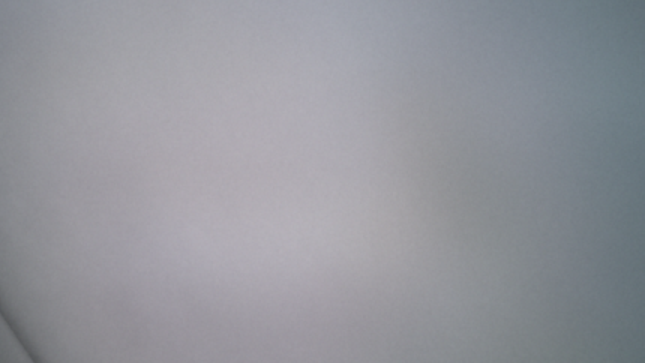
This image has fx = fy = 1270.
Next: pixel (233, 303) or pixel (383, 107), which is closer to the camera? pixel (383, 107)
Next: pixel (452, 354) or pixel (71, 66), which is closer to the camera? pixel (452, 354)
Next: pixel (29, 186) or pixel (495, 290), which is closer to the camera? pixel (495, 290)
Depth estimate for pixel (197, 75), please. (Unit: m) ~0.873 m
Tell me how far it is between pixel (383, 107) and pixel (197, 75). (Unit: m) ~0.189 m
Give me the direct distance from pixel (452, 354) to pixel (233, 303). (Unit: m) ~0.235 m
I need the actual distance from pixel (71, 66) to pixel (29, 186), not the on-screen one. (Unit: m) ~0.197 m
